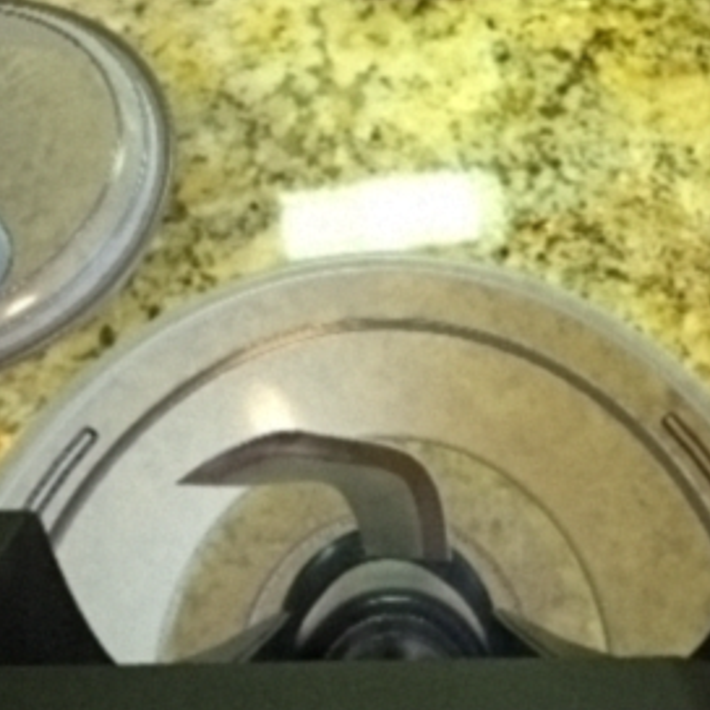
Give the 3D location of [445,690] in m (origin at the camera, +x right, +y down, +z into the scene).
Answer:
(0.004, 0.015, 0.038)

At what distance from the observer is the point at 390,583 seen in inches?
5.64

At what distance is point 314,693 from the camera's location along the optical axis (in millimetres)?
38

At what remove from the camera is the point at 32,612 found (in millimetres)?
51

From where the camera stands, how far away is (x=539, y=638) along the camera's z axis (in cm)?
12.0

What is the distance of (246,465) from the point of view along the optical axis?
0.812ft

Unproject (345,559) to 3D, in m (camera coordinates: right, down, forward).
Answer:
(-0.002, 0.059, 0.242)

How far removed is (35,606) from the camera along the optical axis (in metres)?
0.051

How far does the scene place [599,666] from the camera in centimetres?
3.8

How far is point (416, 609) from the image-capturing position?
136mm

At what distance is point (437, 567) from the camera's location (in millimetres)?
240
